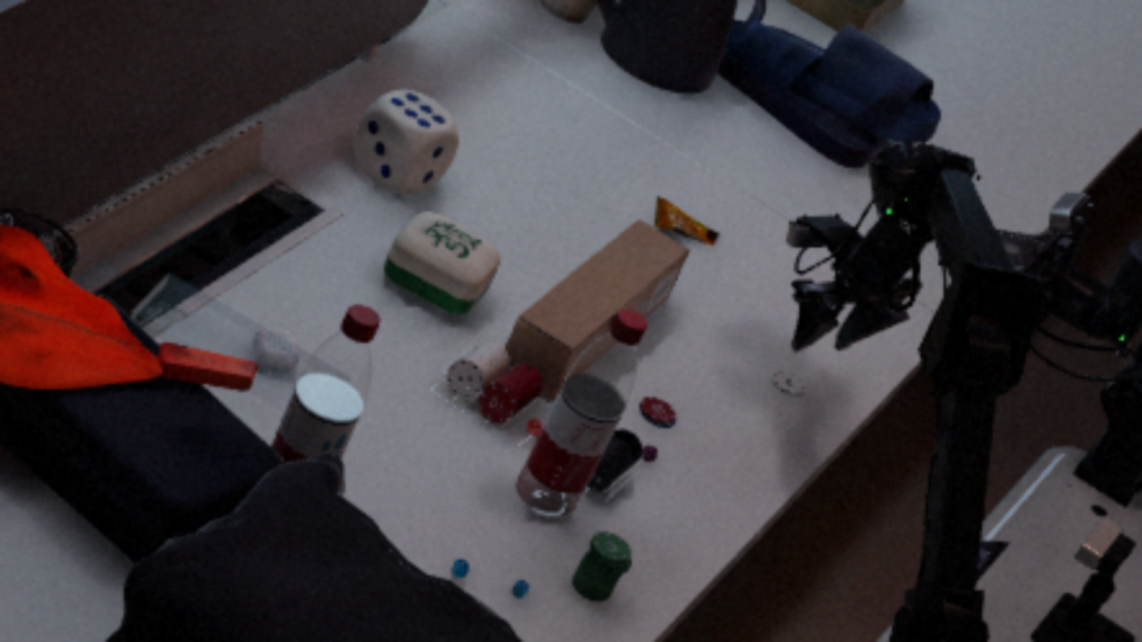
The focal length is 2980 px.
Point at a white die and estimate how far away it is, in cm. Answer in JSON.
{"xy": [416, 148], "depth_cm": 310.7}
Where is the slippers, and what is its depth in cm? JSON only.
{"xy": [818, 91], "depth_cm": 359.3}
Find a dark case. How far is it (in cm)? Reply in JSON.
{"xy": [78, 486], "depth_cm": 256.5}
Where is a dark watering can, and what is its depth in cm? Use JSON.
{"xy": [684, 42], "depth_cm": 350.5}
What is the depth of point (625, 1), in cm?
353.7
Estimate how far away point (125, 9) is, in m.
2.69
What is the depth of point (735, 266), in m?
3.29
